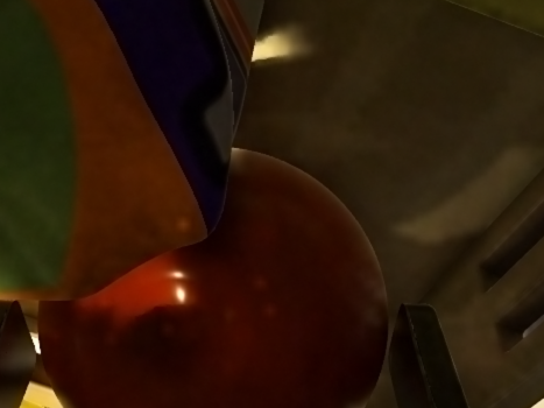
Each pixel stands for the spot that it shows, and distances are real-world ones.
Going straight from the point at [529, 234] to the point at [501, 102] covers 3.7 centimetres.
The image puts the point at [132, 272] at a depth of 10.1 centimetres.
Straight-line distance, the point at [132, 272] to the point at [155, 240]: 3.5 centimetres.
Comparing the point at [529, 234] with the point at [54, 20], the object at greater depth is the point at [529, 234].
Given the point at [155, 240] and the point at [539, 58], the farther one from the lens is the point at [539, 58].
